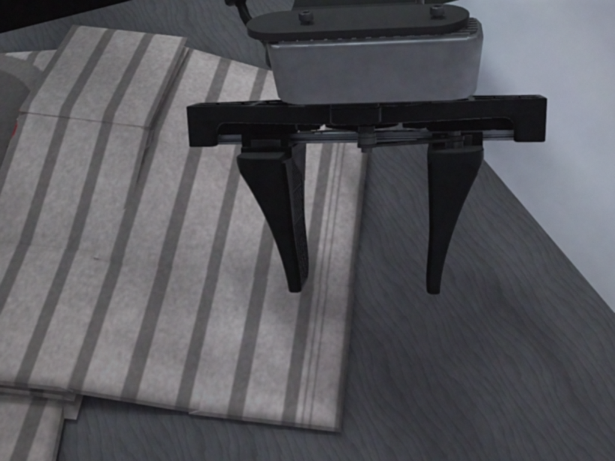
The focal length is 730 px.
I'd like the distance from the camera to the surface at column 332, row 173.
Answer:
From the lens, the surface at column 332, row 173 is about 44.4 centimeters away.
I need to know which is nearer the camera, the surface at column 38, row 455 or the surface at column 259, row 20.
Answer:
Depth-wise, of the surface at column 38, row 455 and the surface at column 259, row 20, the nearer is the surface at column 259, row 20.
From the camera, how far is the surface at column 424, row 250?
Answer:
Judging by eye, the surface at column 424, row 250 is 42.1 centimeters from the camera.
